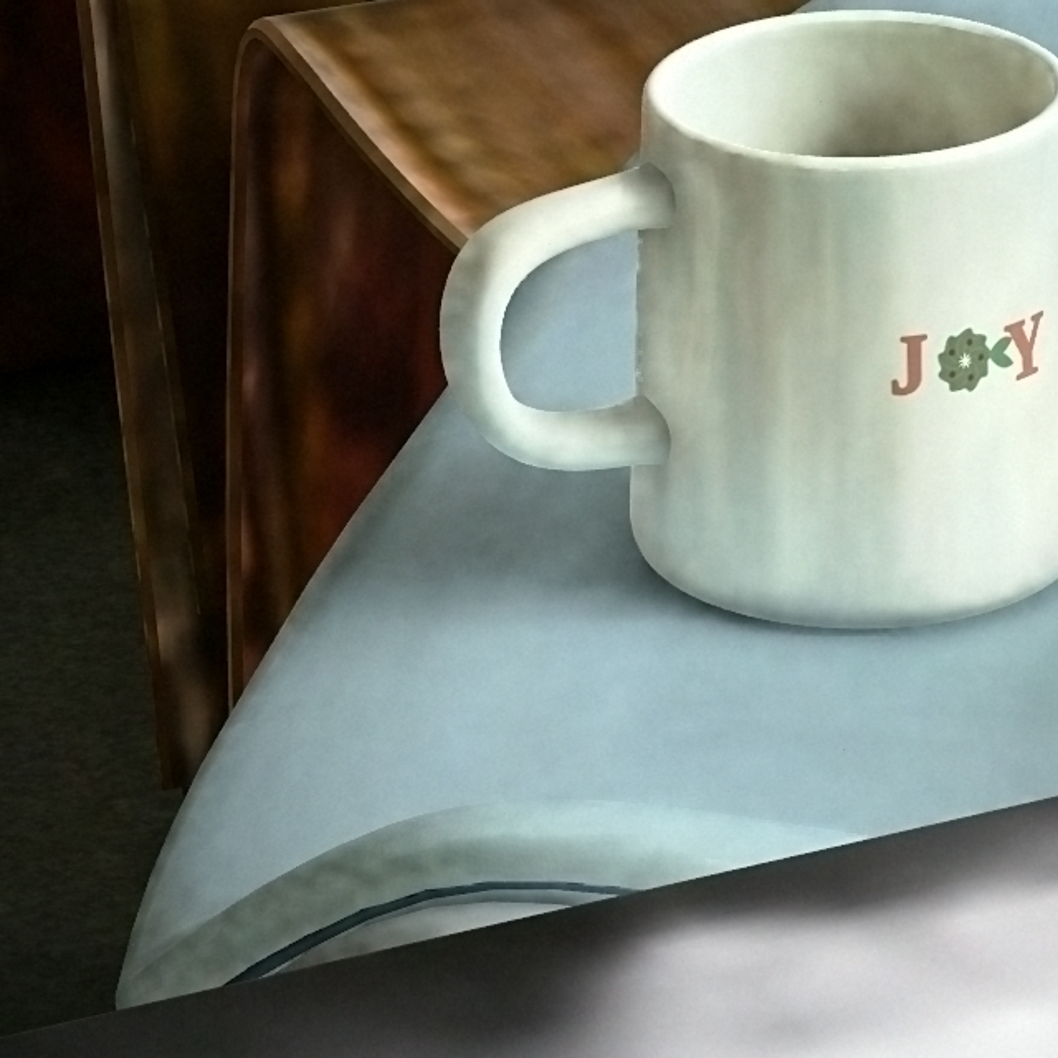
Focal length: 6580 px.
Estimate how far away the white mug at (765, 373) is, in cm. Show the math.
Actual size ≈ 12.8 cm
Edges: (747, 23), (778, 621)
Size in pixels = √((778 − 747)² + (621 − 23)²) = 599 px
Depth = focal length × actual size ÷ size in pixels = 6580 × 12.8 ÷ 599 = 140.6 cm
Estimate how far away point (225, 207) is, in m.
2.438
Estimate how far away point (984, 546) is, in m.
1.343
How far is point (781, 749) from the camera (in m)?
1.284
